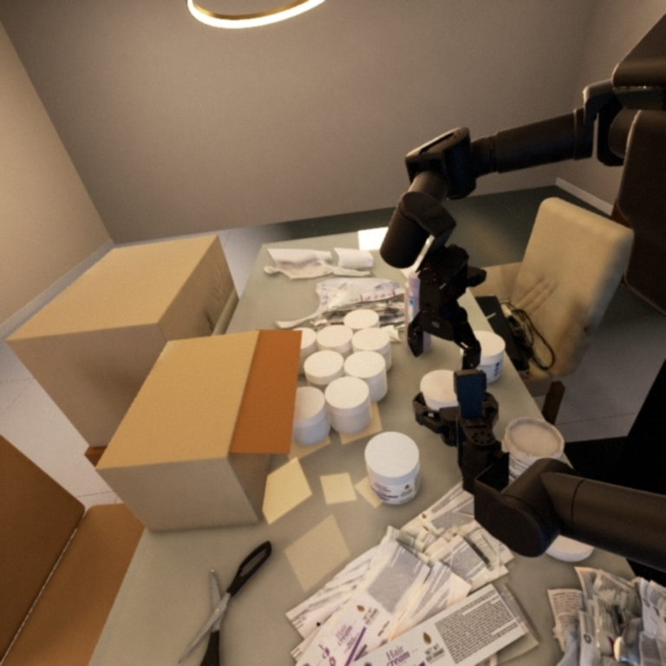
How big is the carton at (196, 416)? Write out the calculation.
Real size ≈ 39.7 cm
Opposite edges: (185, 528), (205, 336)
Size in pixels = √((205 − 185)² + (528 − 336)²) = 193 px
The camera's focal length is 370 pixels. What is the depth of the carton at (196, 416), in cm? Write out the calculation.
Distance = focal length × real size / size in pixels = 370 × 39.7 / 193 = 76.1 cm
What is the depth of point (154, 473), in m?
0.619
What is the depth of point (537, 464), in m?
0.516
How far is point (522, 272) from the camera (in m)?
1.462
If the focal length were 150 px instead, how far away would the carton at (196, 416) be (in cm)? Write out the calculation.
Distance = focal length × real size / size in pixels = 150 × 39.7 / 193 = 30.9 cm
